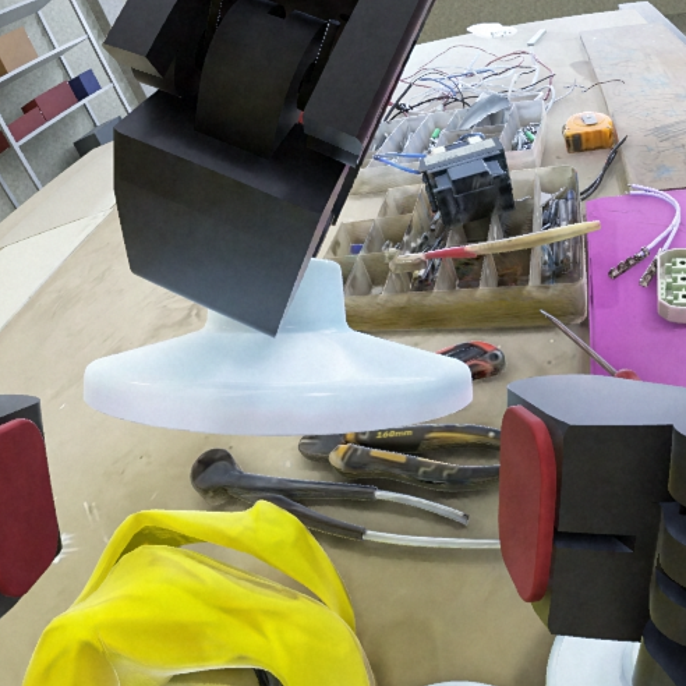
**the camera and the yellow plastic bag seen at <183, 608> less than 80 millimetres apart? Answer in JSON.**
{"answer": false}

**the camera and the white lamp holder seen at <269, 378> less than 82 millimetres apart? Answer in JSON.**
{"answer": false}

**the camera and the point at <184, 36> less than 30 millimetres apart? Answer in JSON.**
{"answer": false}

**the camera and the tape measure seen at <598, 137> less than 400 millimetres apart? Answer in JSON.**
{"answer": false}

